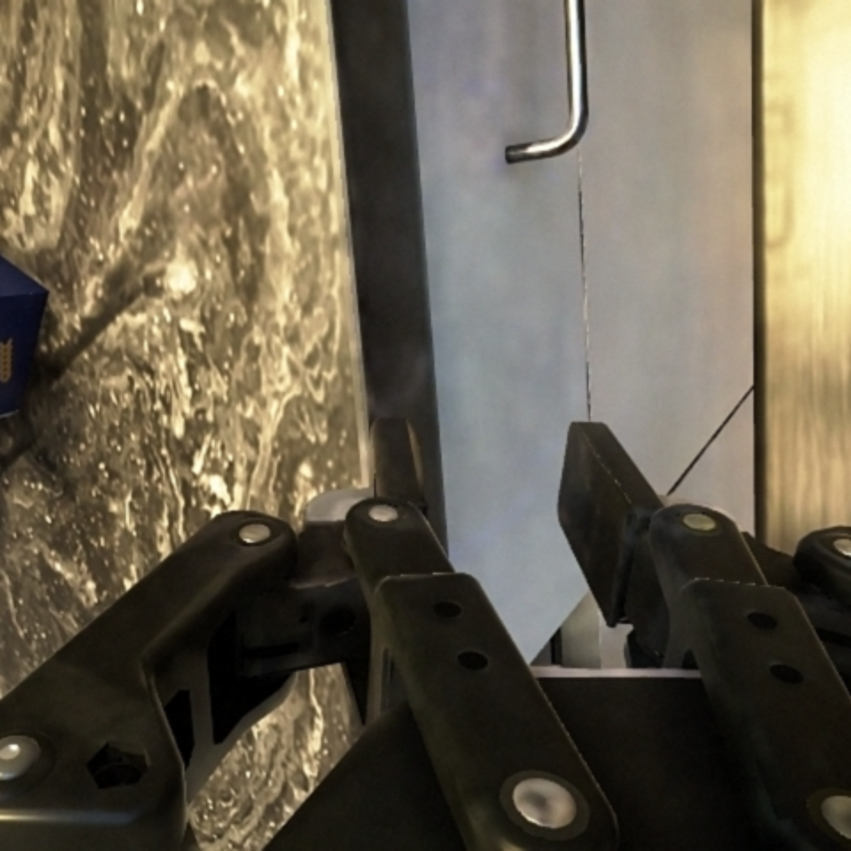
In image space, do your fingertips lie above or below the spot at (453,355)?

The fingertips appear below the spot at (453,355) in the 2D image.

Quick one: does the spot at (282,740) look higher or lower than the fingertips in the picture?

In the picture, the spot at (282,740) appears lower than the fingertips.

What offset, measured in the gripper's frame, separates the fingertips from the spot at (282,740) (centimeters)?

Along the gripper's own axes, the spot at (282,740) is offset from the fingertips by 4.3 centimeters to the left, 10.5 centimeters down and 3.2 centimeters forward.

